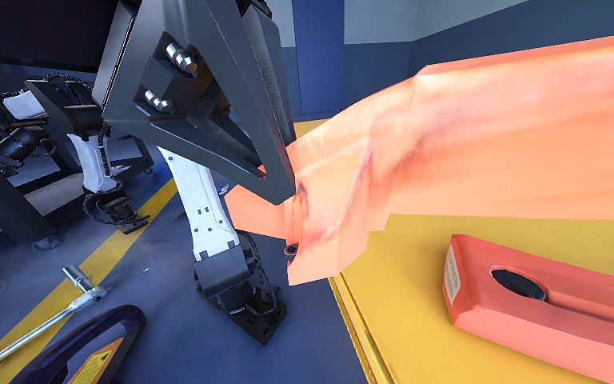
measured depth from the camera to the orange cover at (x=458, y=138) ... 6 cm
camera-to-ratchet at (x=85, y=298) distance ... 38 cm
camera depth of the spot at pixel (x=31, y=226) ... 53 cm
